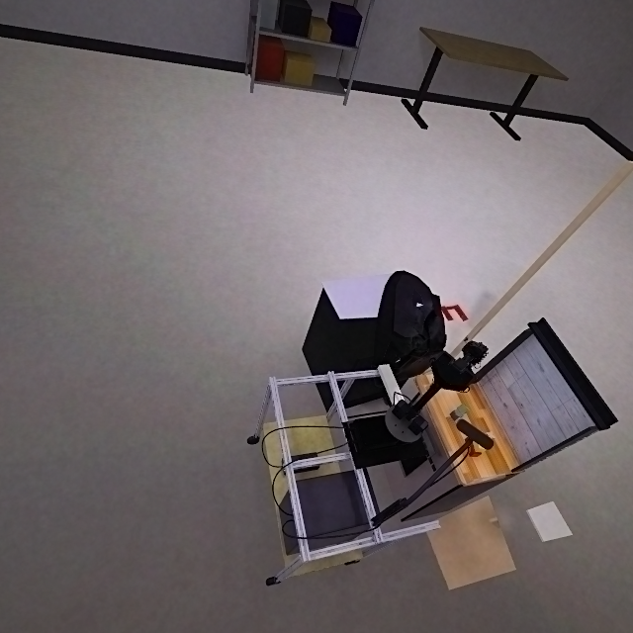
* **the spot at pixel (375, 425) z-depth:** 1.21 metres
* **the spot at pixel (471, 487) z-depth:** 1.33 metres
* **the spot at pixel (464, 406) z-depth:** 1.34 metres
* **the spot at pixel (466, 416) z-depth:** 1.41 metres
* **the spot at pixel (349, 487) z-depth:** 1.22 metres
